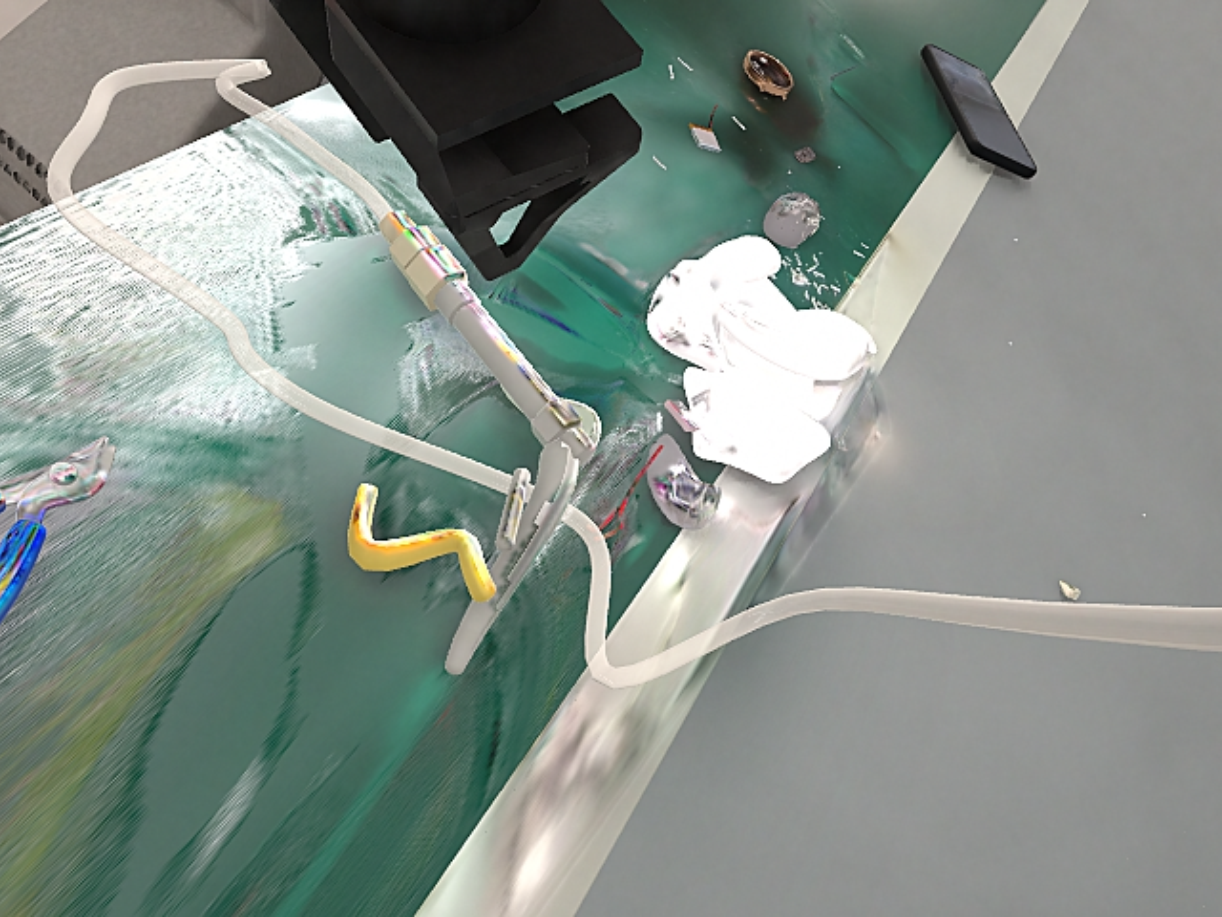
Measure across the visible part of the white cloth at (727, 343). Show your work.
Real size ≈ 13.2 cm
Opposite edges: (660, 282), (830, 437)
Size in pixels = √((830 - 660)² + (437 - 282)²) = 230 px
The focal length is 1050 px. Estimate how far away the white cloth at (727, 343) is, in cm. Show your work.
Depth = focal length · real size / size in pixels = 1050 · 13.2 / 230 = 60.3 cm
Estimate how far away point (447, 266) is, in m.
0.50
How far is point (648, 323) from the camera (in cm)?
58.7
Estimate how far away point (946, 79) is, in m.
0.99
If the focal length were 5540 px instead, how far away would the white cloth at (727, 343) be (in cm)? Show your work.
Depth = focal length · real size / size in pixels = 5540 · 13.2 / 230 = 317.9 cm
